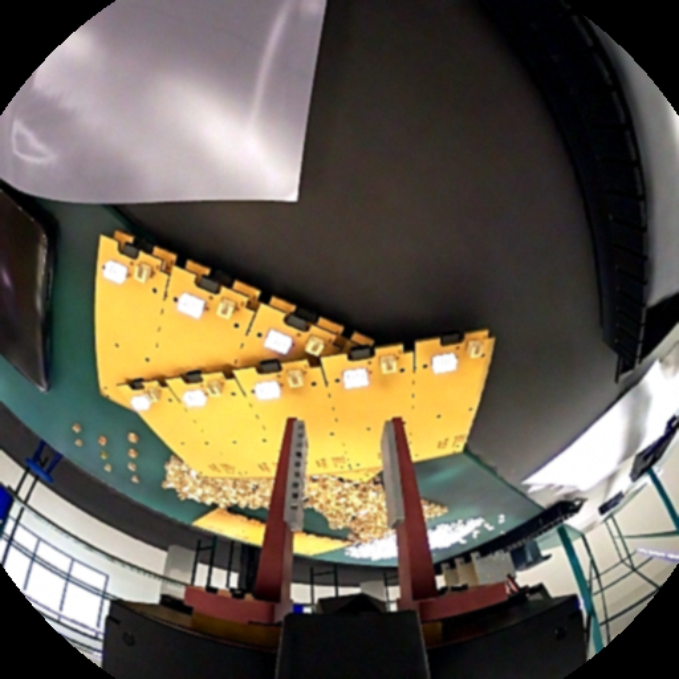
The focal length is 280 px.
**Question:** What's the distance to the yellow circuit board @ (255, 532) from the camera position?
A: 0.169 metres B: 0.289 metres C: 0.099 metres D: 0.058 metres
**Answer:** B: 0.289 metres

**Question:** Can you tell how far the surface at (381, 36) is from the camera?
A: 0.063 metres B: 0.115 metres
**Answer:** A: 0.063 metres

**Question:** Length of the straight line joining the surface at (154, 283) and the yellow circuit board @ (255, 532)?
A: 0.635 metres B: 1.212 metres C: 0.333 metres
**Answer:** C: 0.333 metres

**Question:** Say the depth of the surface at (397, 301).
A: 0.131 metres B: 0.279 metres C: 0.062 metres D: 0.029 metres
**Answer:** A: 0.131 metres

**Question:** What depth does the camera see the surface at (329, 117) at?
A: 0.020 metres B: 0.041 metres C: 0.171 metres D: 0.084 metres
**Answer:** D: 0.084 metres

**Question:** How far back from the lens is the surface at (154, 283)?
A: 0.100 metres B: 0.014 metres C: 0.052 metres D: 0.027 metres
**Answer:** A: 0.100 metres

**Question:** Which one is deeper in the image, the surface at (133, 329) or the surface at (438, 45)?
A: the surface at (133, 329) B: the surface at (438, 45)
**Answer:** A: the surface at (133, 329)

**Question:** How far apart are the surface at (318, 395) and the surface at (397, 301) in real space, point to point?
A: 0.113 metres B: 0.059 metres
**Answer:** B: 0.059 metres

